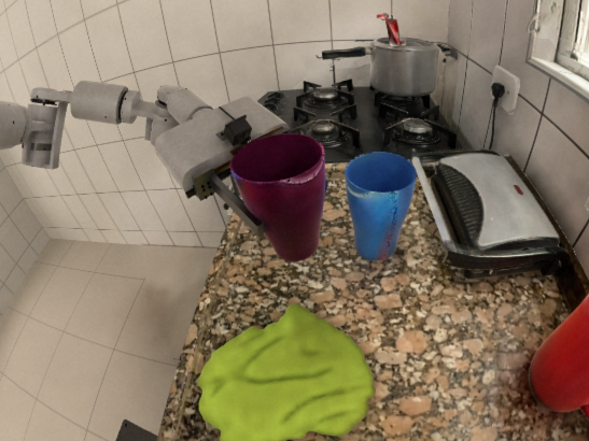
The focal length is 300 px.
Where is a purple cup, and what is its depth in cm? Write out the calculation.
Pixel: (281, 155)
Edge pixels: (277, 134), (277, 254)
Size in pixels = 254 - 134 = 120 px
Actual size ≈ 13.7 cm
Distance = focal length × actual size / size in pixels = 300 × 13.7 / 120 = 34.2 cm
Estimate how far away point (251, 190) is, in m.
0.263
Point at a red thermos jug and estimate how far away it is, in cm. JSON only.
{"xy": [556, 383], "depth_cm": 21.0}
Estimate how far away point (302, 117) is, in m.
0.810
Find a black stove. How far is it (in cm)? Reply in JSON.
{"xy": [387, 142], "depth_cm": 65.5}
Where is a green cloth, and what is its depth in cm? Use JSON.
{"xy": [260, 388], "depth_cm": 27.8}
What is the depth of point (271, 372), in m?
0.292
